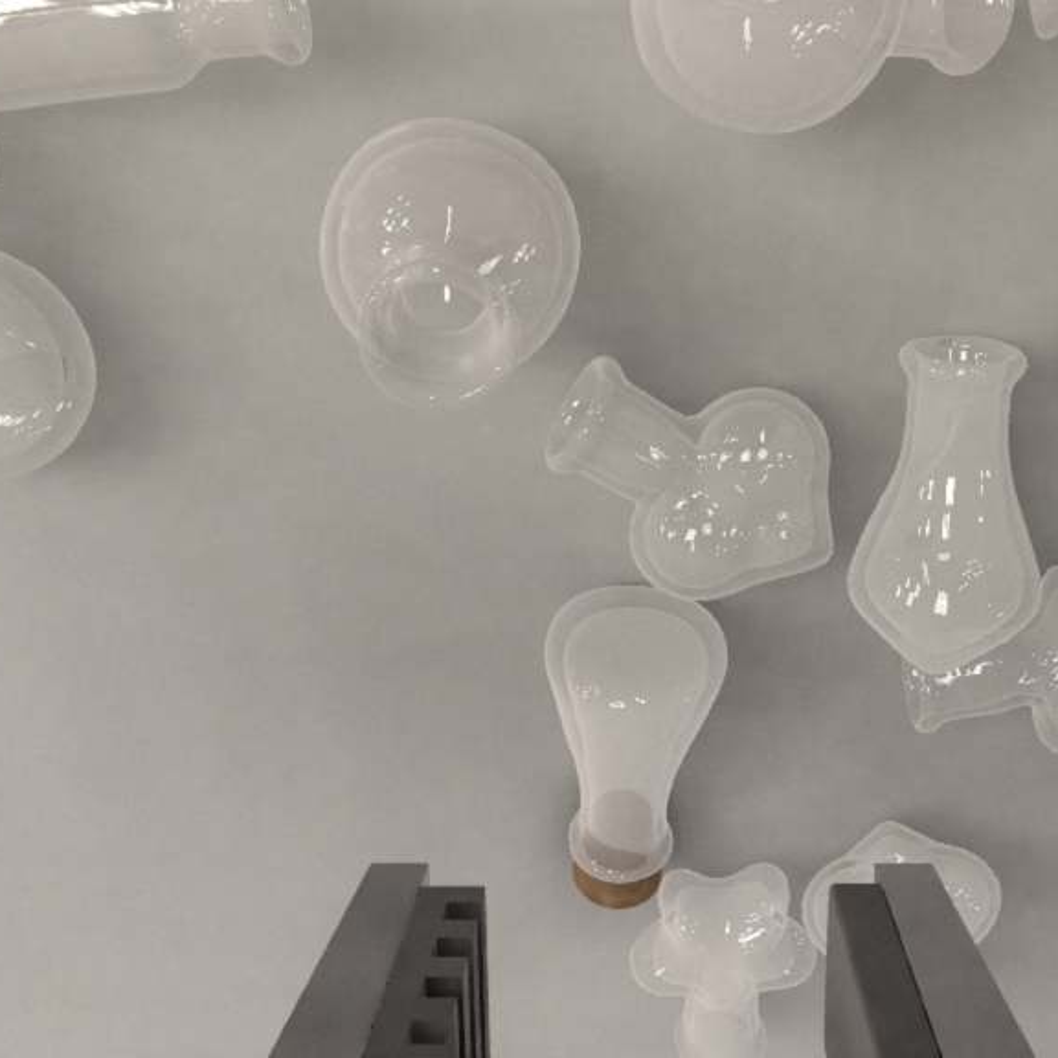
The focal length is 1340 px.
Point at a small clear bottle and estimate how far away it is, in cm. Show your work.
Position in the image: (706, 474)
Edge pixels: (545, 458), (829, 514)
Apparent size = sqrt((829 - 545)^2 + (514 - 458)^2) = 289 px
Actual size: about 2.4 cm
Depth = focal length * actual size / apparent size = 1340 * 2.4 / 289 = 11.1 cm
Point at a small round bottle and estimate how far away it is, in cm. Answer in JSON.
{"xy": [434, 274], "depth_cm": 8.0}
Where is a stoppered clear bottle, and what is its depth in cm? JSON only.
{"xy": [599, 656], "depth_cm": 11.3}
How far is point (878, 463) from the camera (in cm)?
11.8
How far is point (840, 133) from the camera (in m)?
0.102
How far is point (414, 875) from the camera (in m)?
0.082
